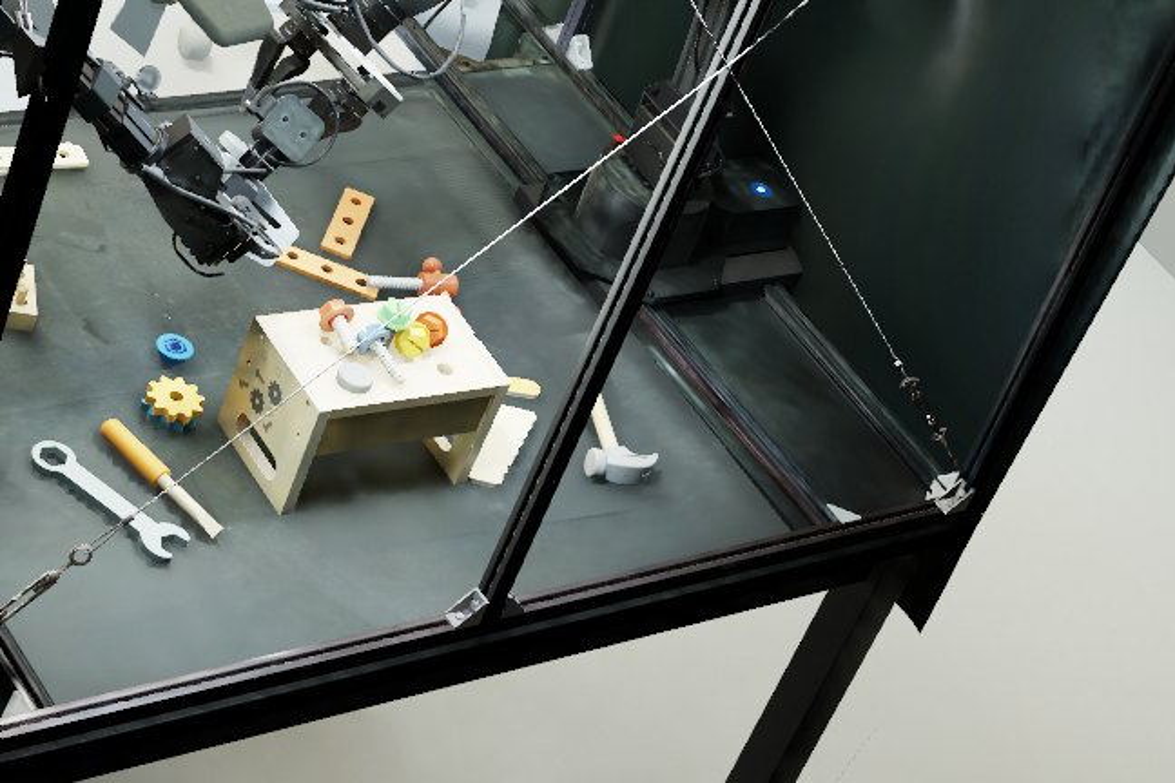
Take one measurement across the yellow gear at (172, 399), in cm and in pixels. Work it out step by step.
Physical span: about 5.1 cm
Endpoints: (147, 394), (202, 405)
Span in the image = sqrt((202 - 147)^2 + (405 - 394)^2) = 56 px
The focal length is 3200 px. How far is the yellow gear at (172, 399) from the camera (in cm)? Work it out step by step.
Depth = focal length * physical span / span in the image = 3200 * 5.1 / 56 = 291.4 cm
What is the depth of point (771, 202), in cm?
336.7
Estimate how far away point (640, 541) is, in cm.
299.4
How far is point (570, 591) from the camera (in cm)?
288.1
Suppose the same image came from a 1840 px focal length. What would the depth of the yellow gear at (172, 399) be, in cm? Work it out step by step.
Depth = focal length * physical span / span in the image = 1840 * 5.1 / 56 = 167.6 cm
